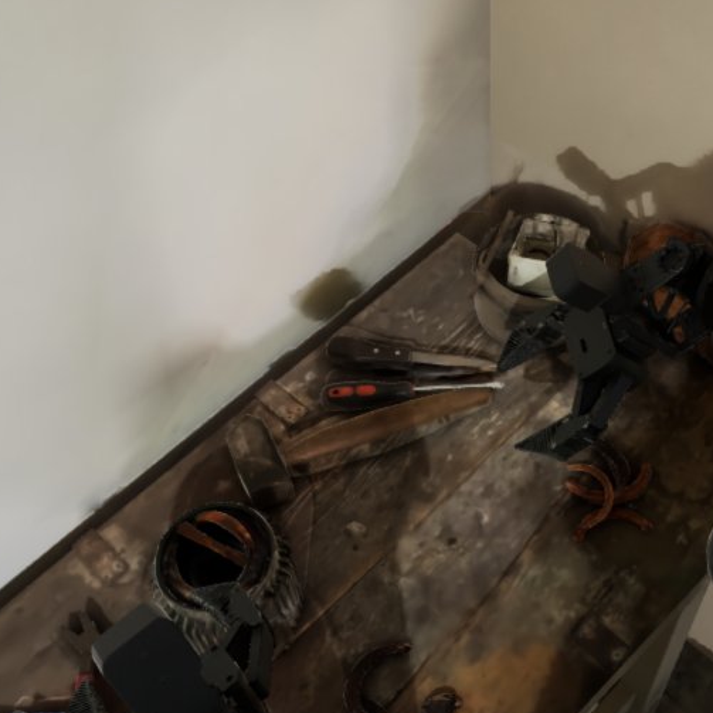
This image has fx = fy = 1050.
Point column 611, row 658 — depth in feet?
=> 3.4 feet
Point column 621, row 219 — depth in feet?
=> 4.4 feet
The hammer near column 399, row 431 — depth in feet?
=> 3.9 feet
